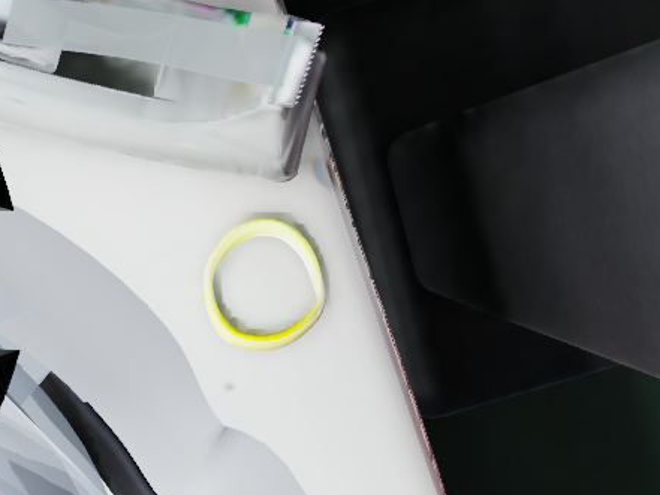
how far is the yellow rubber band @ (313, 314) from the spot at (485, 57) in real life
(A) 55.1 cm
(B) 28.2 cm
=> (A)
how far is the spot at (327, 87) from the spot at (539, 202) in real life
(A) 39.7 cm
(B) 25.3 cm
=> (A)
how far is the spot at (617, 335) from the spot at (415, 68) in real life
(A) 92.9 cm
(B) 46.4 cm
=> (B)
how far is the spot at (602, 281) from the spot at (347, 184) in real life
(A) 44.1 cm
(B) 97.0 cm
=> (A)
Is distance camera to the yellow rubber band @ (313, 314) smaller than 10 cm?
(A) Yes
(B) No
=> (B)
Which sits closer to the camera, the spot at (539, 202) or the spot at (485, 57), in this frame?
(A) the spot at (539, 202)
(B) the spot at (485, 57)
=> (A)
